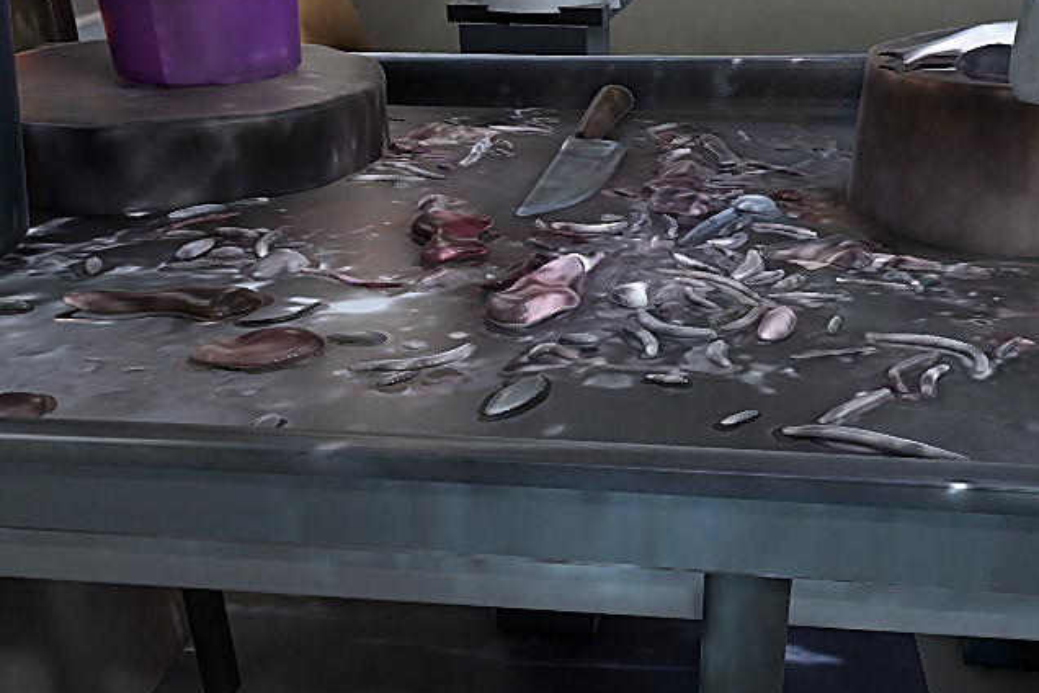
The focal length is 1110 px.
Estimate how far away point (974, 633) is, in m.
0.461
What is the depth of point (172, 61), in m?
0.841
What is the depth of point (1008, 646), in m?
1.445
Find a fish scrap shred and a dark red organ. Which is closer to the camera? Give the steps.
Fish scrap shred: pixel (904, 340), depth ≈ 58.0 cm
Dark red organ: pixel (464, 229), depth ≈ 71.5 cm
Depths: 58.0 < 71.5
Closer: fish scrap shred
